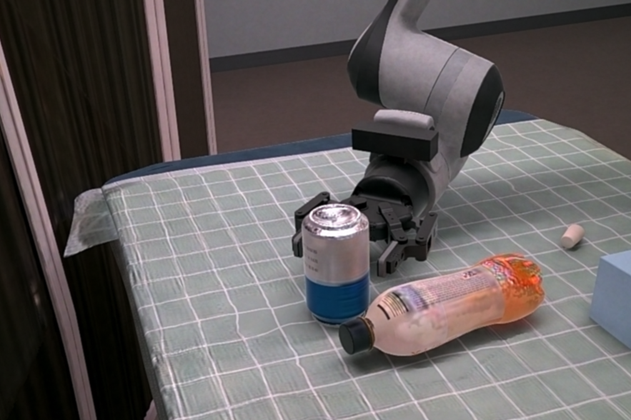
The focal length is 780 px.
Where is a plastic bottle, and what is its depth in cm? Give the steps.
Position in the image: (504, 295)
Edge pixels: (442, 275), (462, 334)
Size in the image = sqrt((462 - 442)^2 + (334 - 275)^2) = 62 px
Actual size ≈ 5.8 cm
Distance from the camera = focal length * actual size / size in the image = 780 * 5.8 / 62 = 73.0 cm
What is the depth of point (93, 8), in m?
1.228
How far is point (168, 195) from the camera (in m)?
1.073
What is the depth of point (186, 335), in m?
0.777
